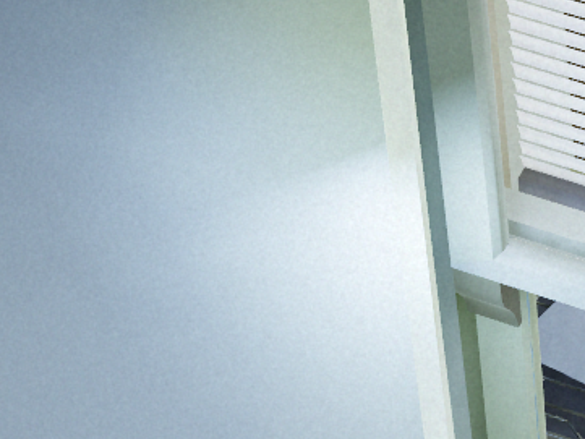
1. what is distance of the surface at (x=297, y=227) to the camera
(Unit: meters)
3.24
2. Let me know the depth of the surface at (x=284, y=428). (Unit: meters)
3.49
3. Determine whether the surface at (x=70, y=407) is positioned at a distance of less than 2 m from the camera. Yes or no?
No
4. Work out how far the surface at (x=70, y=407) is from the surface at (x=208, y=83). (Unit: meters)
0.61
5. distance from camera to the surface at (x=370, y=357)? (Unit: meters)
3.33
